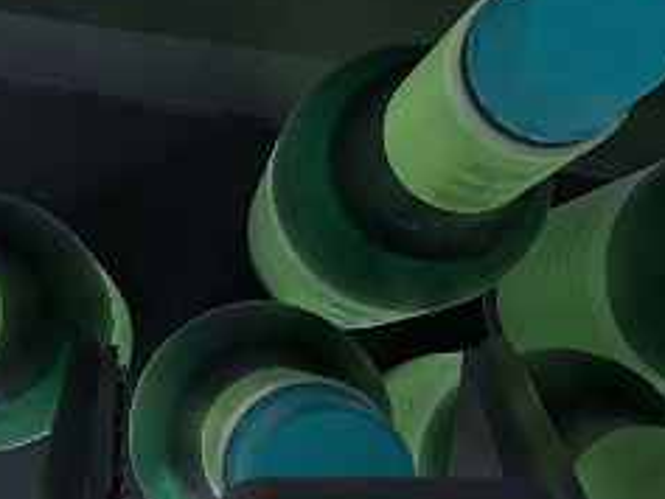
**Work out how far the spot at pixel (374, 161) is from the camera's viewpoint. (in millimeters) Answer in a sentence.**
Relative to the camera, the spot at pixel (374, 161) sits at a depth of 227 mm.

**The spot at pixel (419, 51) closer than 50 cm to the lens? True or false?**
True.

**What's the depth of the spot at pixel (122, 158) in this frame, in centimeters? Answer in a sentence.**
From the lens, the spot at pixel (122, 158) is about 38.3 cm away.

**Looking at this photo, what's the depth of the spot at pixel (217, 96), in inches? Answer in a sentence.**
The z-distance from the camera to the spot at pixel (217, 96) is 14.7 in.

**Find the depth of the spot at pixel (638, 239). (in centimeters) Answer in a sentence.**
The distance between the lens and the spot at pixel (638, 239) is 26.2 cm.

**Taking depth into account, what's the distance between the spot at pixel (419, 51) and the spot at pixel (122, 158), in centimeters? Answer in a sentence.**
Measured in 3D, the distance from the spot at pixel (419, 51) to the spot at pixel (122, 158) is 15.0 cm.

